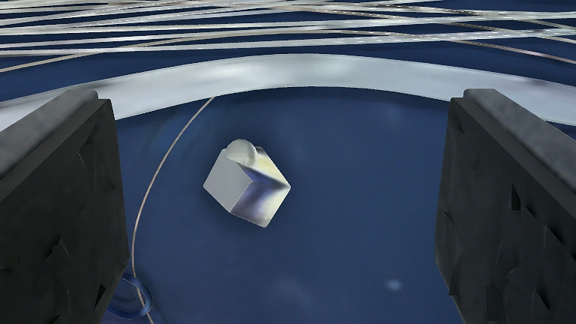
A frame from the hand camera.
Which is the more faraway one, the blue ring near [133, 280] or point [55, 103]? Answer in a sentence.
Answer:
Between the blue ring near [133, 280] and point [55, 103], the more distant from the lens is the blue ring near [133, 280].
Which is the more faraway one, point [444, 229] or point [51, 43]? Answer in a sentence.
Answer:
Between point [444, 229] and point [51, 43], the more distant from the lens is point [51, 43].
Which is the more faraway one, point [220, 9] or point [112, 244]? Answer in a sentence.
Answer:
Between point [220, 9] and point [112, 244], the more distant from the lens is point [220, 9].
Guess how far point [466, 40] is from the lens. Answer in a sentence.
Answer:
The image puts point [466, 40] at a depth of 15.1 centimeters.
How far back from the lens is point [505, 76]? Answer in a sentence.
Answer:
From where the picture was taken, point [505, 76] is about 15.0 centimeters away.
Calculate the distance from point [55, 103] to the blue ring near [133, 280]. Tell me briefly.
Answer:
Straight-line distance, point [55, 103] to the blue ring near [133, 280]: 11.6 centimeters.
